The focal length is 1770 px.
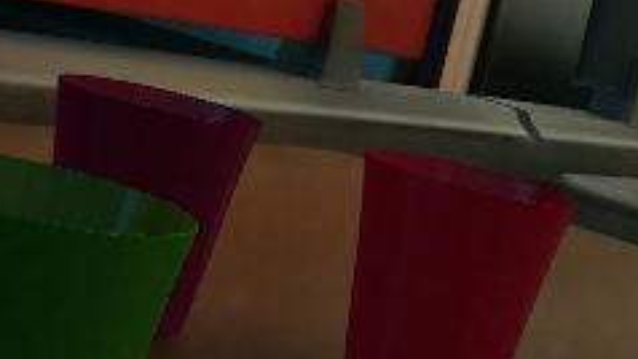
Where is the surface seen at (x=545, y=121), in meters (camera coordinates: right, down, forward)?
(0.216, -0.056, 1.717)

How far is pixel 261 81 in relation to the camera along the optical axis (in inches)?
53.14

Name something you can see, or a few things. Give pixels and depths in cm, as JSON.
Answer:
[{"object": "pinkish red plastic cup", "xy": [454, 221], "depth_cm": 60.4}]

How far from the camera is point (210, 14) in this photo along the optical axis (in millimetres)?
1310

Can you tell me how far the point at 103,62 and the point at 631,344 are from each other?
47.2cm

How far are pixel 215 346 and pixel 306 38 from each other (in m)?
0.779

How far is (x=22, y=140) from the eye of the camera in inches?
41.05

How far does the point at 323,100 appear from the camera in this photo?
140.9 cm

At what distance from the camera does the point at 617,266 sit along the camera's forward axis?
112.7 centimetres

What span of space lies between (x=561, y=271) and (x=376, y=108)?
0.447 metres

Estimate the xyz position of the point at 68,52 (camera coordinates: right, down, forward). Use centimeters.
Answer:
(-16.7, -8.5, 117.7)

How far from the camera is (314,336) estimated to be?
2.342 ft

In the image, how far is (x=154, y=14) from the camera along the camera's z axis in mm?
1260

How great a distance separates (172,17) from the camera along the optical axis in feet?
4.189
